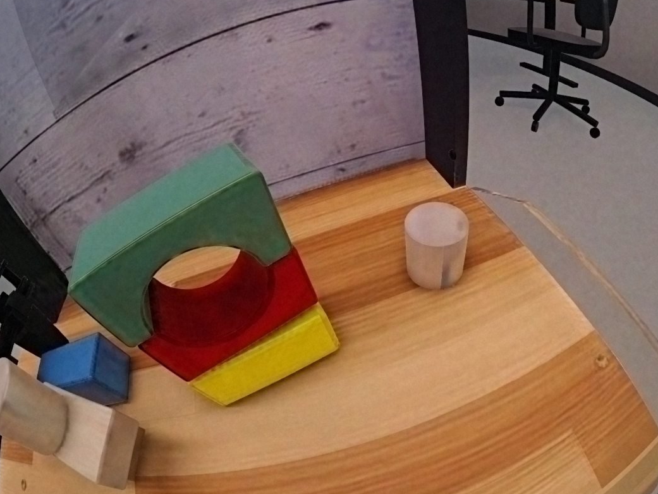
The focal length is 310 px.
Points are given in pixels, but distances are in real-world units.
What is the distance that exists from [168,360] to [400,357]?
8.8 centimetres

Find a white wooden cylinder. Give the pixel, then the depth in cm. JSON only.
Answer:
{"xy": [48, 405], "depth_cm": 6.9}

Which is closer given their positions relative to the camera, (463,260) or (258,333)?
(258,333)

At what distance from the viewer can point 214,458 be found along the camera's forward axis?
0.334ft

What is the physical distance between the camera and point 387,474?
87mm

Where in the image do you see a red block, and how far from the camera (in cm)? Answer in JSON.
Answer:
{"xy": [181, 343], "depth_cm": 8.7}

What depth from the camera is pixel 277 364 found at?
0.114 meters

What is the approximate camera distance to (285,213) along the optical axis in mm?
205

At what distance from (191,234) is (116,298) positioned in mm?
28

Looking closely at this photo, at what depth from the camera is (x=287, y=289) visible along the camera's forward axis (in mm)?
99

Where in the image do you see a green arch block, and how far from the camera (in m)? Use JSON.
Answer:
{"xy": [107, 286], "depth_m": 0.064}

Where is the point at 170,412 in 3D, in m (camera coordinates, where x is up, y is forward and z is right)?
(-0.078, 0.120, -0.076)

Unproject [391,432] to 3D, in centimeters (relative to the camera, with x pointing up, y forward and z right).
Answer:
(-6.9, 9.8, 2.2)

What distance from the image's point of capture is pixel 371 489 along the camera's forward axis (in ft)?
0.277

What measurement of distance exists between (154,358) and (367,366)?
8.1cm

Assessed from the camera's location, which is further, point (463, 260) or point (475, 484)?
point (463, 260)

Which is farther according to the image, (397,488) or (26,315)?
(26,315)

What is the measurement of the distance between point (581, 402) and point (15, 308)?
0.904 ft

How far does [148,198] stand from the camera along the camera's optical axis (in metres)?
0.077

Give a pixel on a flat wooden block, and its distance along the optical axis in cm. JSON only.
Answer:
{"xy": [107, 428], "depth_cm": 7.2}

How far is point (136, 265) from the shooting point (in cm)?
6.6

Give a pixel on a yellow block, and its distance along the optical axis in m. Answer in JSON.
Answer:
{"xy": [244, 372], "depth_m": 0.108}
